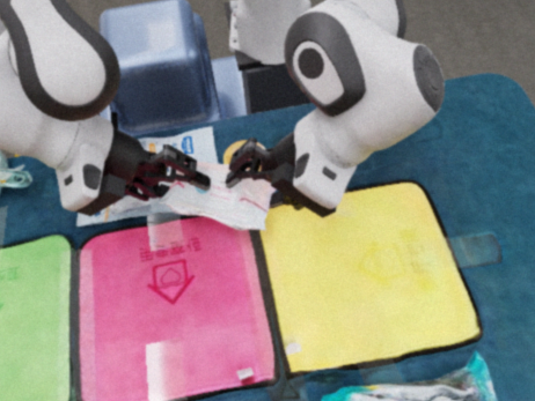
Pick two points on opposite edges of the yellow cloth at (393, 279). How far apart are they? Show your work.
Actual size ≈ 40.2 cm
Edges: (249, 315), (501, 254)
Size in the image = √((501 - 249)² + (315 - 254)²) = 259 px
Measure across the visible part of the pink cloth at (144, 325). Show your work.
Actual size ≈ 28.9 cm
Edges: (57, 354), (245, 293)
Size in the image = √((245 - 57)² + (354 - 293)²) = 198 px
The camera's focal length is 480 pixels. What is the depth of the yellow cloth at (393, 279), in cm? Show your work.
Depth = focal length · actual size / size in the image = 480 · 40.2 / 259 = 74.5 cm
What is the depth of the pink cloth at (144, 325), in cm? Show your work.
Depth = focal length · actual size / size in the image = 480 · 28.9 / 198 = 70.1 cm
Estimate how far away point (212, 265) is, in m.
0.757
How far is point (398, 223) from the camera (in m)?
0.772
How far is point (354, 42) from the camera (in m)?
0.491
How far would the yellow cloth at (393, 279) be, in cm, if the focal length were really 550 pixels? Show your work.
Depth = focal length · actual size / size in the image = 550 · 40.2 / 259 = 85.4 cm
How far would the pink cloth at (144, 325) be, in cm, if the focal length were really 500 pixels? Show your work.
Depth = focal length · actual size / size in the image = 500 · 28.9 / 198 = 73.0 cm
